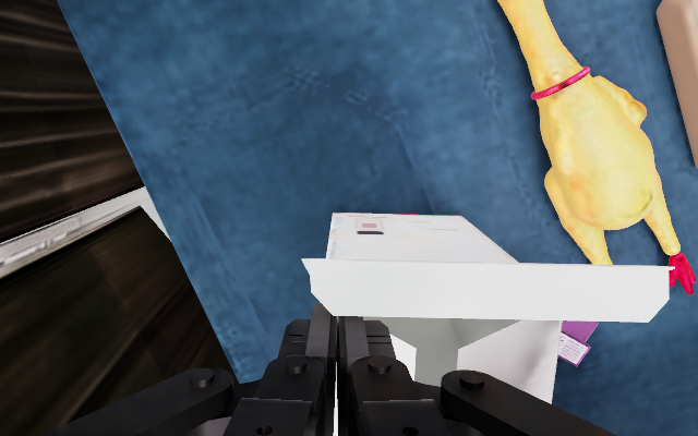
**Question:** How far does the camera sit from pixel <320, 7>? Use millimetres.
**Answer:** 392 mm

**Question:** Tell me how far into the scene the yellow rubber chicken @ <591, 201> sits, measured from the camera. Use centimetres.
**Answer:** 36.9 cm

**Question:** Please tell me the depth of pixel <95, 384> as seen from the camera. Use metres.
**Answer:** 0.655 m

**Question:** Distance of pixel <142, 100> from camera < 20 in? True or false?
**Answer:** True

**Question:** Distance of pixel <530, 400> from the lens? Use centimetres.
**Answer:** 10.2 cm

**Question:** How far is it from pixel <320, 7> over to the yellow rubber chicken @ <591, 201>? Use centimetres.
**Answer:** 23.5 cm

